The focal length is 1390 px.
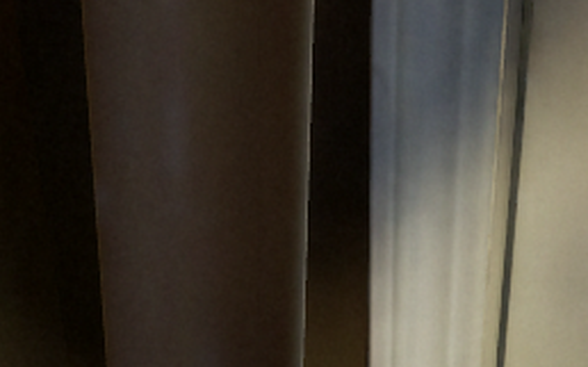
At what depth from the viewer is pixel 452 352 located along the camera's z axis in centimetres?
68.5

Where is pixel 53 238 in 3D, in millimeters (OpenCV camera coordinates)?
(-129, 29, 739)

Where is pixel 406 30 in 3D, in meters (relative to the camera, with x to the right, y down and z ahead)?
(0.048, -0.065, 0.597)

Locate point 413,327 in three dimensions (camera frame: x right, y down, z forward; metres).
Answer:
(0.059, 0.071, 0.681)

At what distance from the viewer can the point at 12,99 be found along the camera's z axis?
67.9 centimetres

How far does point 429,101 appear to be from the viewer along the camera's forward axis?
61.4 centimetres

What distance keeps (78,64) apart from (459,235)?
0.659ft

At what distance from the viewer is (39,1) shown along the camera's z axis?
662mm

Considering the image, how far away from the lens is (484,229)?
2.106 ft

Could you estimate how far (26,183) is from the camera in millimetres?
705

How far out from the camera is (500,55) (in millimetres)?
595

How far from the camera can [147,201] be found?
0.128 m

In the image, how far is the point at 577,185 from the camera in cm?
61.9
